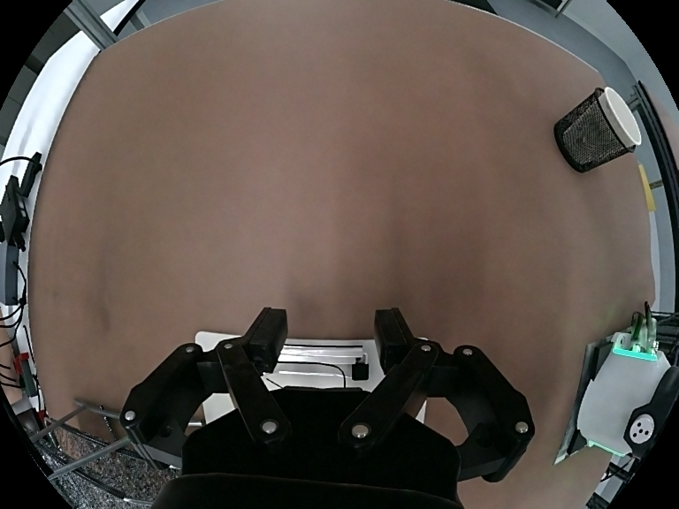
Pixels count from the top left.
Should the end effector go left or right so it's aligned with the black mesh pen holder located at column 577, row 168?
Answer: Right, judging by the image.
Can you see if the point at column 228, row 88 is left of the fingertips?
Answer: Yes.
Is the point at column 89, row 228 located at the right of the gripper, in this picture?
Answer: No.
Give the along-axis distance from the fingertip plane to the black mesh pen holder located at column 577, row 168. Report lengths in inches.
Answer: 3.2 in in the pointing direction.
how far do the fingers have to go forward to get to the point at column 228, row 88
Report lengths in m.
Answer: 0.108 m in the pointing direction.
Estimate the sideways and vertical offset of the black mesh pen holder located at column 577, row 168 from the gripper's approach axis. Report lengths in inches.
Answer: The gripper should go 12.8 in to the right and 5.8 in up.
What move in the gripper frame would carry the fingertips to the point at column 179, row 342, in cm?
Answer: Measured from the fingertips in the gripper frame, the point at column 179, row 342 lies 15.5 cm to the left, 5.2 cm down and 2.8 cm forward.
